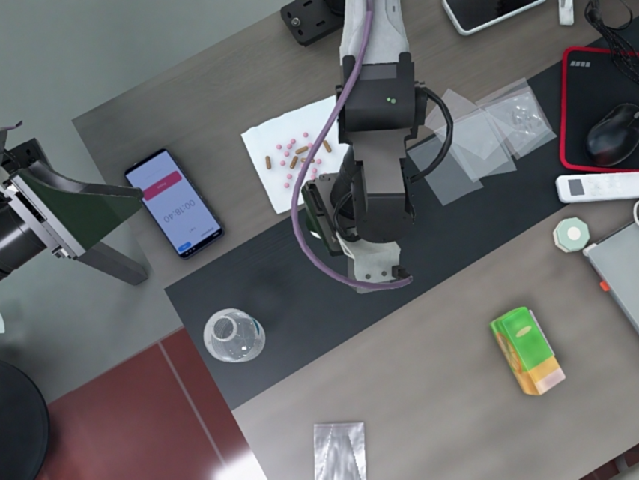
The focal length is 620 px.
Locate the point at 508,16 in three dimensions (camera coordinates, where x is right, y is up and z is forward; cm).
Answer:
(29.9, 35.5, 97.1)

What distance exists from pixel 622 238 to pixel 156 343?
1.184 meters

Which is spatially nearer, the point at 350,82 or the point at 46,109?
the point at 350,82

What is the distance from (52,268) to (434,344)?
1.201 metres

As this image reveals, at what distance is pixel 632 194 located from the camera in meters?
0.902

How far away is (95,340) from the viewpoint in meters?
1.640

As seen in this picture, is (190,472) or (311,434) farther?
(190,472)

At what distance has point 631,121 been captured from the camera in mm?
900

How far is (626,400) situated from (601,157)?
350mm

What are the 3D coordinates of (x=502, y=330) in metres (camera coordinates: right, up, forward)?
(0.246, -0.121, 0.824)

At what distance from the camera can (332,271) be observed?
587 mm

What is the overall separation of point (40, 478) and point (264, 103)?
3.904 feet

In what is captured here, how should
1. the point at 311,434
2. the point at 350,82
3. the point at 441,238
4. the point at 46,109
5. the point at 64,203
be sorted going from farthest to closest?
the point at 46,109
the point at 441,238
the point at 311,434
the point at 64,203
the point at 350,82

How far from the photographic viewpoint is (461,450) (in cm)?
84.4

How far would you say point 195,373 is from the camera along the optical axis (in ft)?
5.312

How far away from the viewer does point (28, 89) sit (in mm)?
1792

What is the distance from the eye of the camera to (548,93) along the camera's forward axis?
0.953 meters
